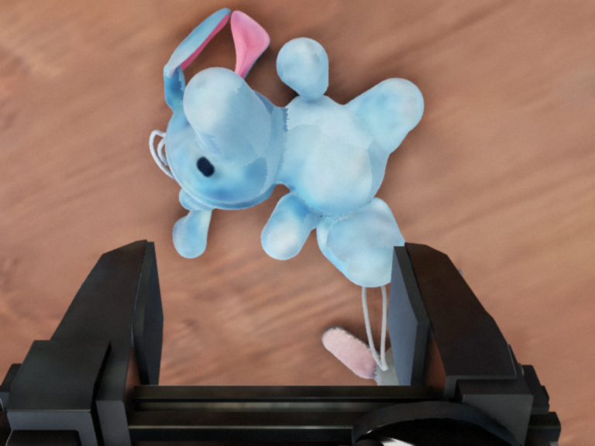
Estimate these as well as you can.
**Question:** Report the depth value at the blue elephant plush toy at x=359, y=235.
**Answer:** About 7.7 inches.

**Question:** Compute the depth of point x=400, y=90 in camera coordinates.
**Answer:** It's roughly 7.5 inches from the lens.

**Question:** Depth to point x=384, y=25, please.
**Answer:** That's 7.8 inches.

